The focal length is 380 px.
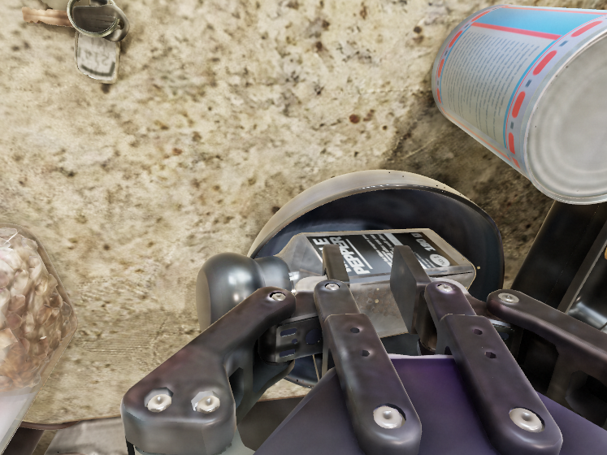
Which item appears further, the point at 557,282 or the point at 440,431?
the point at 557,282

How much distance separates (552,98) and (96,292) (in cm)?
34.0

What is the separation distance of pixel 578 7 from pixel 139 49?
0.27 meters

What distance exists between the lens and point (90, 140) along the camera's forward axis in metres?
0.26

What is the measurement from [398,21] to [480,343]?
0.20m

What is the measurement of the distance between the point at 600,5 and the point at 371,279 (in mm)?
215

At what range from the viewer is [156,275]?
318mm

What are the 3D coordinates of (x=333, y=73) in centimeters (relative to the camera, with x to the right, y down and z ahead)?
(1.9, -9.7, 24.2)

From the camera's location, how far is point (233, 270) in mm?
195

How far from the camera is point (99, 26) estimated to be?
0.698 feet

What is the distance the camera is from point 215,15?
222 millimetres

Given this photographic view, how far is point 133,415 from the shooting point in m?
0.08

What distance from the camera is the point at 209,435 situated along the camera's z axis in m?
0.07

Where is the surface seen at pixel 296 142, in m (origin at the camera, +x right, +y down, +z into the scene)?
(-0.005, -0.059, 0.264)

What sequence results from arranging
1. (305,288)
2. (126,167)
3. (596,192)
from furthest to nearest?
(126,167), (596,192), (305,288)

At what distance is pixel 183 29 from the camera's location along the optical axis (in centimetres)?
22.5

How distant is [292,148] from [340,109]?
0.04m

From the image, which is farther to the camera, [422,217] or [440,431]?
[422,217]

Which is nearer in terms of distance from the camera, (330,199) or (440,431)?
(440,431)

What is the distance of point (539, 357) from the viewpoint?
0.389ft

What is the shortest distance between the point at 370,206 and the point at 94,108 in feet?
0.65

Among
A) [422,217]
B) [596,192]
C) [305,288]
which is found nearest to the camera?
[305,288]

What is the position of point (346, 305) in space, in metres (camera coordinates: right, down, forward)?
(0.013, 0.023, 0.115)
